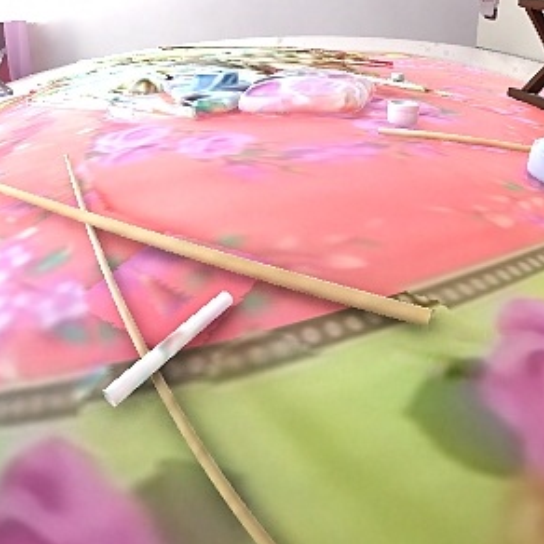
Q1. What's the extra depth of the pale rounded slab near (315, 99) beyond the long thin stick near (140, 235), in mm?
A1. Around 240 mm.

Q2. By how much does the camera's distance to the spot at (518, 235) exceed its distance to the thin stalk near (259, 535), in mm?
A2. Around 124 mm.

Q3. i need the depth for the spot at (73, 334)
Answer in mm.
A3. Around 173 mm.

